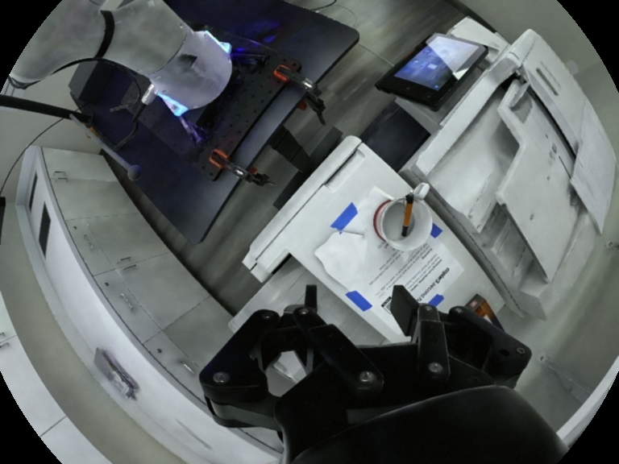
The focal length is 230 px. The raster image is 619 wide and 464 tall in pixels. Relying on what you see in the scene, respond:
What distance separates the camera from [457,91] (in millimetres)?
408

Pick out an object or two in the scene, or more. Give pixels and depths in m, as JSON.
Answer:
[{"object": "drawer", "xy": [168, 353], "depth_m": 0.912}, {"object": "cabinet door", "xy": [122, 242], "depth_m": 1.188}, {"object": "document feeder", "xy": [492, 183], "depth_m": 0.377}]

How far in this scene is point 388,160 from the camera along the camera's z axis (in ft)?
1.902

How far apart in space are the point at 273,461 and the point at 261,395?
4.441 feet

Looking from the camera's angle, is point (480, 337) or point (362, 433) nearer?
point (362, 433)

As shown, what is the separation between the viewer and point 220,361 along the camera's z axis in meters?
0.073

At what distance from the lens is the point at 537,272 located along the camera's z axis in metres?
0.332

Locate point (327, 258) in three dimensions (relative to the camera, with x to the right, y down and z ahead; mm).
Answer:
(37, 53, 470)

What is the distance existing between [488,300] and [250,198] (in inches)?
55.75

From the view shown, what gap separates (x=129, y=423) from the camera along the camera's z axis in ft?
2.455

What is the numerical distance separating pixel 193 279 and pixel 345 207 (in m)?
1.446

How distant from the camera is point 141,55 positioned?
0.195m

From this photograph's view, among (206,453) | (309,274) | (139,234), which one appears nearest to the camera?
(309,274)

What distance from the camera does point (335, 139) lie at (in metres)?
1.314

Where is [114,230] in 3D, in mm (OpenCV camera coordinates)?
(-1308, -8, 1191)

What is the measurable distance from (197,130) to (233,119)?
2.97 inches

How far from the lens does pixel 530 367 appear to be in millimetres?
346

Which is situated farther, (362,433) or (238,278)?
(238,278)
